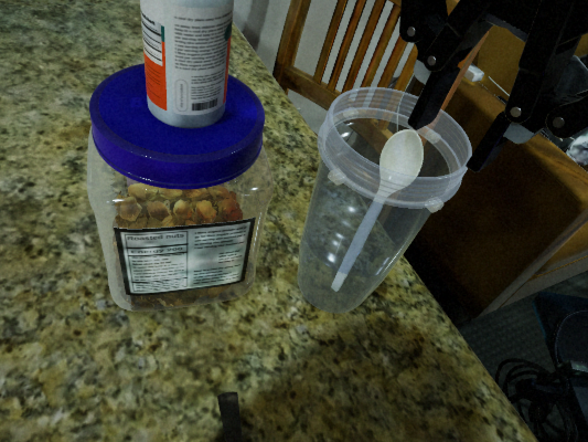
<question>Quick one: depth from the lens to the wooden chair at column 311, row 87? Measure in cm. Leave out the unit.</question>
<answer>115.4</answer>
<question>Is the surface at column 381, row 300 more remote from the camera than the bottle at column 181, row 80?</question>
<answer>Yes</answer>
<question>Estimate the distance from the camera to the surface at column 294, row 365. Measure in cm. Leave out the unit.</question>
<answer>36.7</answer>
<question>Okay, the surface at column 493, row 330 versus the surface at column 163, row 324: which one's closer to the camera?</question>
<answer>surface at column 163, row 324</answer>
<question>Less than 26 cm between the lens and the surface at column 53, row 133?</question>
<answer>No</answer>
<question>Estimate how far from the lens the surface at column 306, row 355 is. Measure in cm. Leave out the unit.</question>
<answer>37.5</answer>
